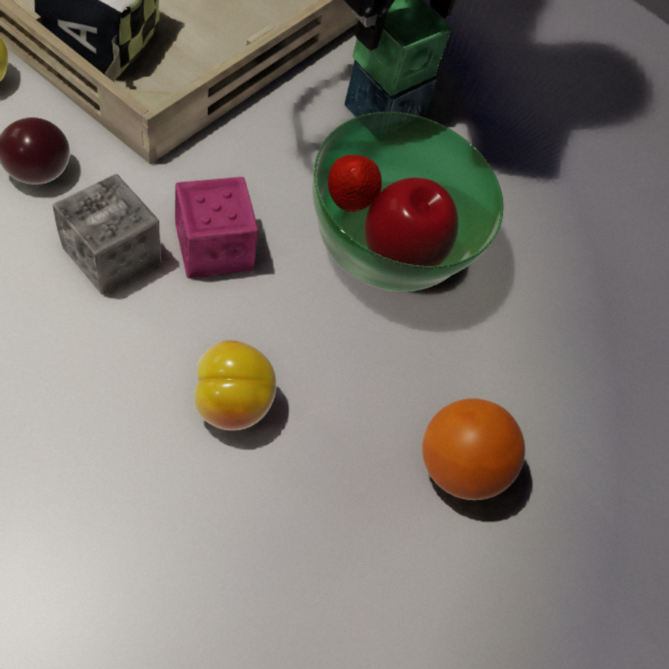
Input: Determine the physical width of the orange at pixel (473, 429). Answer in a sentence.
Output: The estimated width of the orange at pixel (473, 429) is 0.072 meters.
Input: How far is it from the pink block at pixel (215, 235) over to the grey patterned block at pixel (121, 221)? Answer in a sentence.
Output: A straight line from the pink block at pixel (215, 235) to the grey patterned block at pixel (121, 221) would be 0.068 meters long.
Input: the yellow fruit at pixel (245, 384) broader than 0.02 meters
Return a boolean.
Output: true
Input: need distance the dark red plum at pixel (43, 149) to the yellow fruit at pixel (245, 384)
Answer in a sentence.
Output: Taking depth into account, the dark red plum at pixel (43, 149) and the yellow fruit at pixel (245, 384) are 0.255 meters apart.
